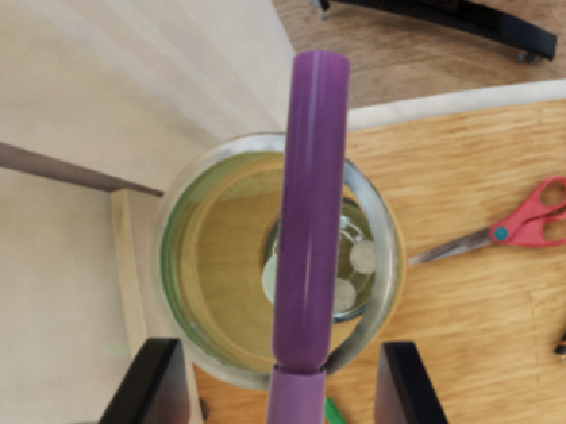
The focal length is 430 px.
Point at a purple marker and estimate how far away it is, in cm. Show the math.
Location: (303, 323)
Edges: (298, 375), (322, 50)
Apparent span = sqrt((322 - 298)**2 + (375 - 50)**2) = 326 px
True span ~ 9.3 cm
Depth = focal length * true span / apparent span = 430 * 9.3 / 326 = 12.3 cm
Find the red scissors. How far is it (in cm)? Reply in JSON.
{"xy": [530, 232], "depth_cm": 26.7}
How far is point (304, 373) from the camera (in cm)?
11.8
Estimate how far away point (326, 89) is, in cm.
11.7
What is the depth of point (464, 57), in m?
0.990
